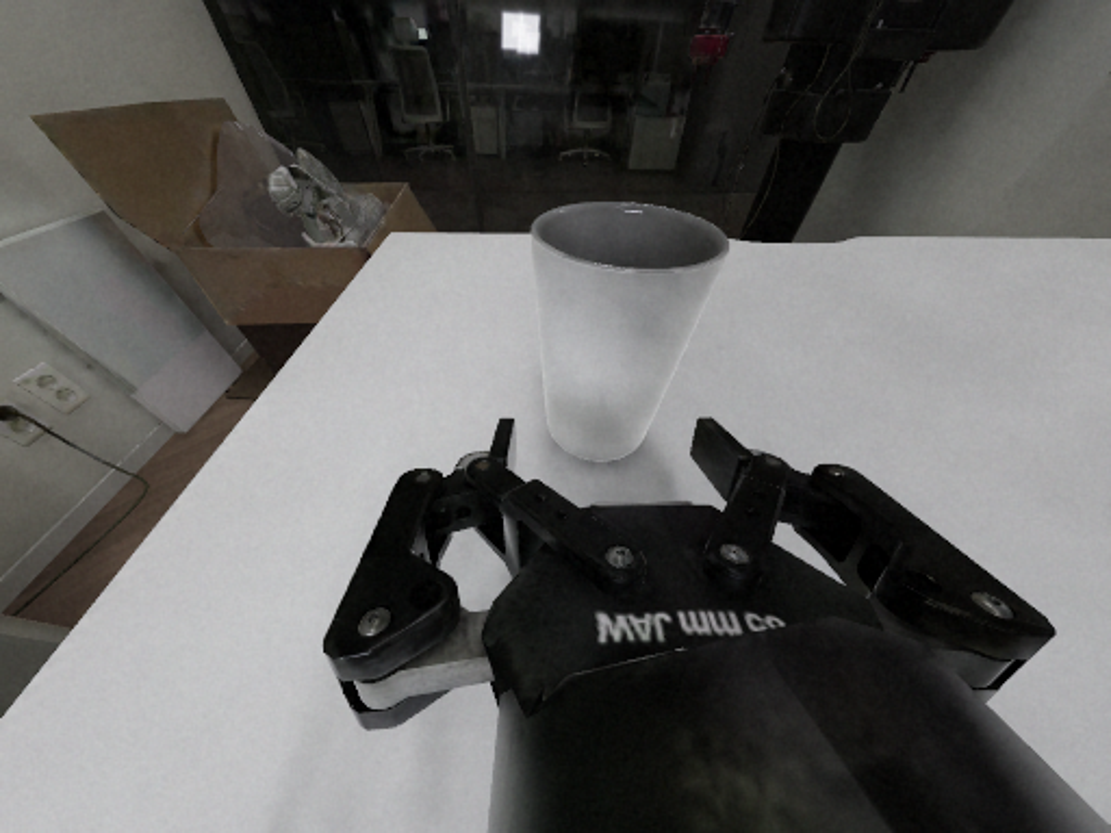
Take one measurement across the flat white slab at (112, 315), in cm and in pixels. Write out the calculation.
True size: about 33.5 cm
Endpoints: (78, 353), (155, 270)
Size in pixels = sqrt((155 - 78)^2 + (353 - 270)^2) = 113 px
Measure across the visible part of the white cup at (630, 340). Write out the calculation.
True size: about 13.8 cm
Endpoints: (630, 202), (630, 453)
Size in pixels = 453 - 202 = 251 px
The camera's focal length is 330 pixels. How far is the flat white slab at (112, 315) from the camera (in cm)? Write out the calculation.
Distance from the camera = focal length * true size / size in pixels = 330 * 33.5 / 113 = 97.8 cm
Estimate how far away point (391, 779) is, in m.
0.119
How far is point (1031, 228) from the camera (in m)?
1.074
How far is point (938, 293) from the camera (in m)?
0.396
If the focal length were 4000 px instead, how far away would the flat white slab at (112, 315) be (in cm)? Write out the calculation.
Distance from the camera = focal length * true size / size in pixels = 4000 * 33.5 / 113 = 1185.8 cm
